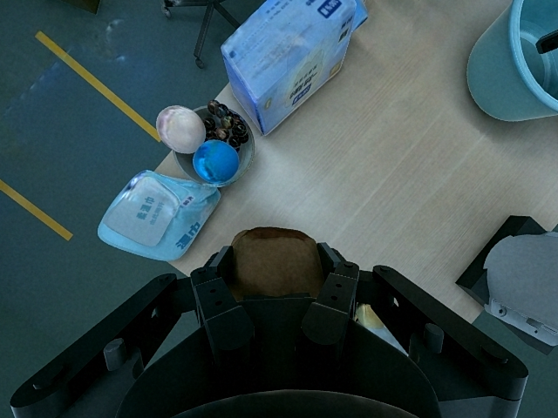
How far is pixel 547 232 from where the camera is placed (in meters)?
0.315

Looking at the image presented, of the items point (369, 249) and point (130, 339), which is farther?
point (369, 249)

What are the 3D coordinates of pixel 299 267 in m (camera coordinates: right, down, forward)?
(0.014, 0.041, 0.122)

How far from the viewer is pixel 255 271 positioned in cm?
11.9

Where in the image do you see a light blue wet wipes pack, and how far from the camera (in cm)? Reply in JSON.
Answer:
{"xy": [163, 210], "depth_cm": 26.7}

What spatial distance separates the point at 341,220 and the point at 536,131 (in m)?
0.419

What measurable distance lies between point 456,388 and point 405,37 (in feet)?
1.611

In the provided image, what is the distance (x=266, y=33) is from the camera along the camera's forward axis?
0.722ft

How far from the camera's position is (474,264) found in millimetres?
333

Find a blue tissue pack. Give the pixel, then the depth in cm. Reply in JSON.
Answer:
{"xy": [279, 44], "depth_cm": 22.1}

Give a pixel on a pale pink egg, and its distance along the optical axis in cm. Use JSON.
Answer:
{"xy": [176, 126], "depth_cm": 21.4}

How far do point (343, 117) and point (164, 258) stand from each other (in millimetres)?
394

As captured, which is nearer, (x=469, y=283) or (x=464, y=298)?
(x=469, y=283)

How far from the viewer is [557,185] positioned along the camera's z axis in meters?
0.344

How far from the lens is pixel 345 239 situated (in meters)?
0.328

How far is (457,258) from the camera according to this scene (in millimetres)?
340

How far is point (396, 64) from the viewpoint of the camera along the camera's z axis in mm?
321

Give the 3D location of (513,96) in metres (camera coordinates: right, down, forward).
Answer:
(0.369, -0.177, 0.274)

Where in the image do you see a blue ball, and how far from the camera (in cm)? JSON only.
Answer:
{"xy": [206, 161], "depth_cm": 23.2}

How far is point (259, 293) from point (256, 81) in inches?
9.62

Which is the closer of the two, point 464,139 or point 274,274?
point 274,274

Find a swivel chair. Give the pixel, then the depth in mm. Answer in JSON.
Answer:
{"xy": [200, 62], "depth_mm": 1005}
